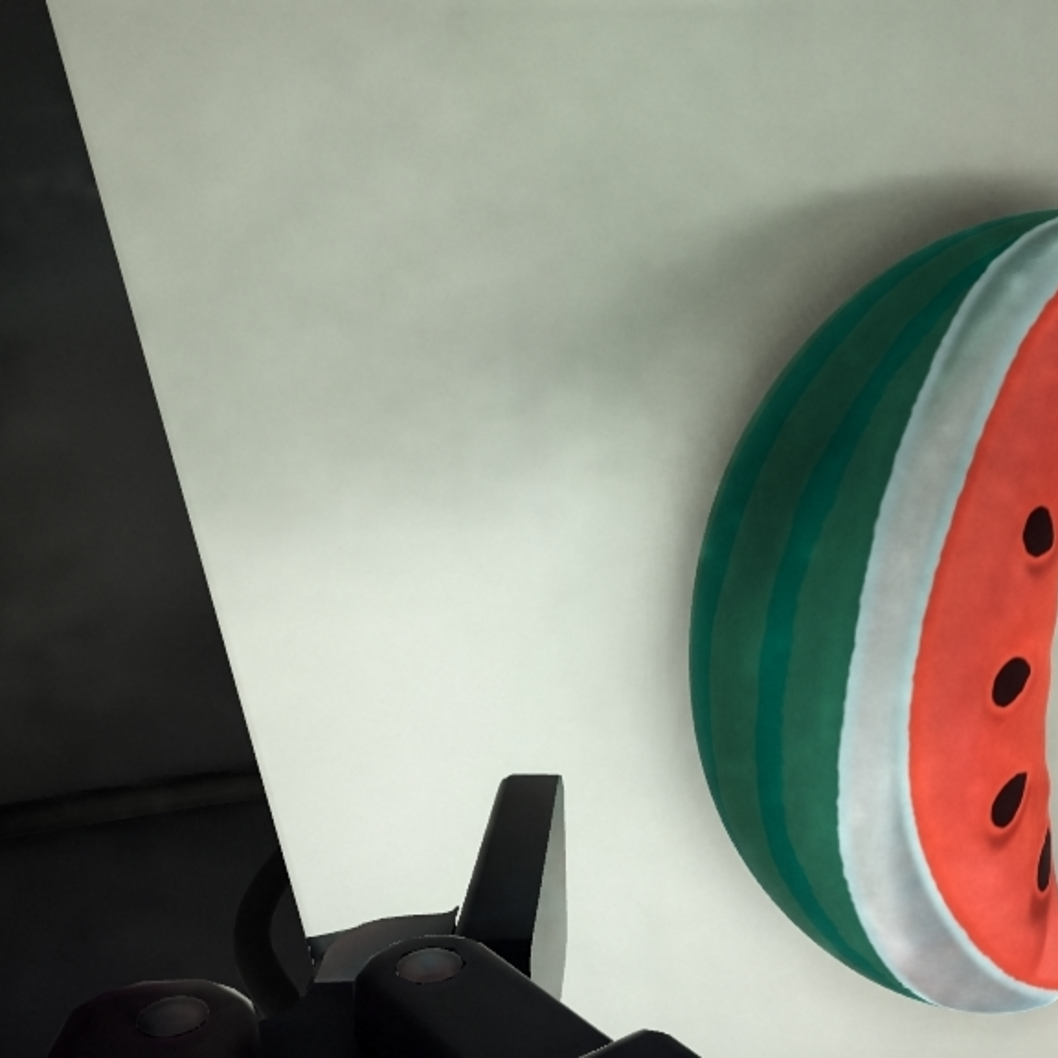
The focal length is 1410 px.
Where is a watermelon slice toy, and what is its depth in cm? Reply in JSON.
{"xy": [930, 480], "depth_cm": 18.8}
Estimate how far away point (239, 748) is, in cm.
106.3
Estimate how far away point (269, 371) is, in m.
0.228
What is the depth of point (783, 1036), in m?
0.258
